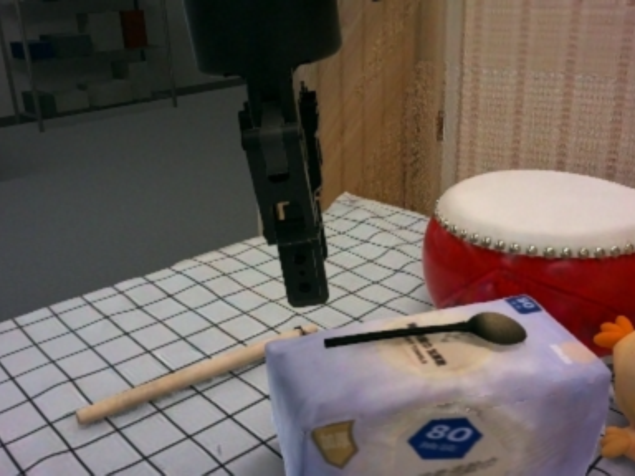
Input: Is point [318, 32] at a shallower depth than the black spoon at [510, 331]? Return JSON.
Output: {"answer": true}
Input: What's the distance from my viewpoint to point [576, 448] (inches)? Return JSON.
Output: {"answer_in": 17.5}
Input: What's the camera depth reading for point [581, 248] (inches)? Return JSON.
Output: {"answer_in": 21.7}
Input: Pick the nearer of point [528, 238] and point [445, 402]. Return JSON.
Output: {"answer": "point [445, 402]"}
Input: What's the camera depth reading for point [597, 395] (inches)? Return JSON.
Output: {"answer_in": 17.0}
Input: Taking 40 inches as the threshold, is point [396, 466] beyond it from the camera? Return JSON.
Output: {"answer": false}
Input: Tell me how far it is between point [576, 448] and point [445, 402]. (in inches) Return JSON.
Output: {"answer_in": 4.2}
